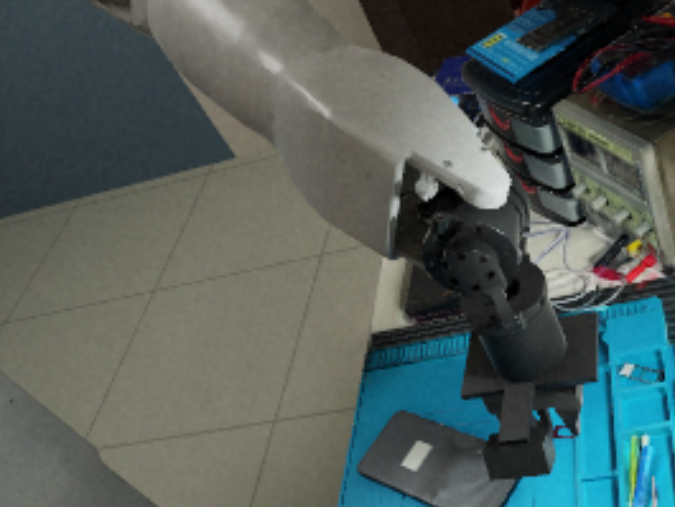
I'm trying to tell which is farther from the camera, the surface at (350, 143) or the dark phone at (444, 464).
Answer:
The dark phone at (444, 464).
I'm trying to tell which is farther from the camera, the surface at (141, 11) or the surface at (513, 416).
Answer:
The surface at (141, 11).
I'm trying to tell which is farther from the camera, the surface at (638, 72) or the surface at (574, 363).
Answer:
The surface at (638, 72).
